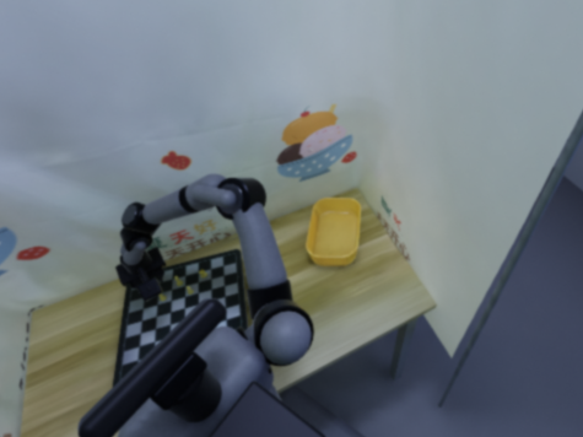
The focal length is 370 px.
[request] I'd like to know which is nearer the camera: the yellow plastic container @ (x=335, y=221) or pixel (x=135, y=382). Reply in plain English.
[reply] Looking at the yellow plastic container @ (x=335, y=221) and pixel (x=135, y=382), what sits nearer the lens is pixel (x=135, y=382).
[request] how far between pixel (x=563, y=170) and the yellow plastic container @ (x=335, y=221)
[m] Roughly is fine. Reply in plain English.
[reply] The 3D distance between pixel (x=563, y=170) and the yellow plastic container @ (x=335, y=221) comes to 0.89 meters.
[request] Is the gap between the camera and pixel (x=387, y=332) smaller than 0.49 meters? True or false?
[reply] false
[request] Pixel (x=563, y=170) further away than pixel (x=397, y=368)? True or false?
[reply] false
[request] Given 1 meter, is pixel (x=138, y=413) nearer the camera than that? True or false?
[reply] true
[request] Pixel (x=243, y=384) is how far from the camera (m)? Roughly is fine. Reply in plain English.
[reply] The camera depth at pixel (x=243, y=384) is 0.61 meters.
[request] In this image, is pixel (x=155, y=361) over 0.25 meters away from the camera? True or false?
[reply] true
